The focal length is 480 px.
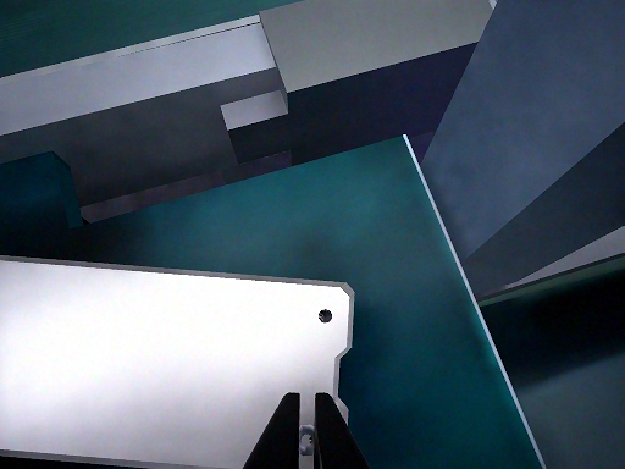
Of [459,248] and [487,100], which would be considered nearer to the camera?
[487,100]

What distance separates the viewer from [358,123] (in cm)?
20.1

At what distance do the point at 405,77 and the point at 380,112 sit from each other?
22 millimetres

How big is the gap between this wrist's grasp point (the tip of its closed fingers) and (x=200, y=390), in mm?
35

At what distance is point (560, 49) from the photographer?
0.09 m

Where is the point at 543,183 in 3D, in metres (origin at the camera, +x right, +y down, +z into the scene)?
(0.054, -0.012, 0.111)

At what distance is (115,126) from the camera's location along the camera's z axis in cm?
17.6

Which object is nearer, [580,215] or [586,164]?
[586,164]

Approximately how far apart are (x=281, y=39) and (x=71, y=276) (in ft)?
0.35

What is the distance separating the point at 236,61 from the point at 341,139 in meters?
0.06

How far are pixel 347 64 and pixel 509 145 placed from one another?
71 mm

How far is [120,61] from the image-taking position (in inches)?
6.72

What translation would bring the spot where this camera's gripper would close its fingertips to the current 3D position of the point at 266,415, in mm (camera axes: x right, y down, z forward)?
(-11, 7, 19)

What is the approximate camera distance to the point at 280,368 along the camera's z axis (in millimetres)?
129

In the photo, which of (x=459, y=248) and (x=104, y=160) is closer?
(x=459, y=248)

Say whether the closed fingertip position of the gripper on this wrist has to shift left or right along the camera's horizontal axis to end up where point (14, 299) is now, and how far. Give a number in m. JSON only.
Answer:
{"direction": "left", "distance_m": 0.082}

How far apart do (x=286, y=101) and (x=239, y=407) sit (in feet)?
0.34

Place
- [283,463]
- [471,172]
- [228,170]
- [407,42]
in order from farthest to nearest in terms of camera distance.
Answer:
[228,170]
[407,42]
[471,172]
[283,463]

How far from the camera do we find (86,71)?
16.9cm

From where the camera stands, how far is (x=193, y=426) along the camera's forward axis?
0.12 m

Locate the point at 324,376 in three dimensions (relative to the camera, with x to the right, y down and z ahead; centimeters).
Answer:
(0.3, 3.8, 12.8)

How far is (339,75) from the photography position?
166 millimetres

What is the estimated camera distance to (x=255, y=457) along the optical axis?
2.95 inches

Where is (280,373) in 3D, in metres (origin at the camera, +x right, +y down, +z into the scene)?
(-0.009, 0.037, 0.128)

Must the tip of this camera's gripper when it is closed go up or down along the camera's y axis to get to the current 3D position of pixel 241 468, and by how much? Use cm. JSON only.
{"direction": "down", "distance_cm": 1.9}

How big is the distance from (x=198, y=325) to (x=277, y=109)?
87mm

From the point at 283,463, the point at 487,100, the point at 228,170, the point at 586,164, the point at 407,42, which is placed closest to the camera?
the point at 283,463
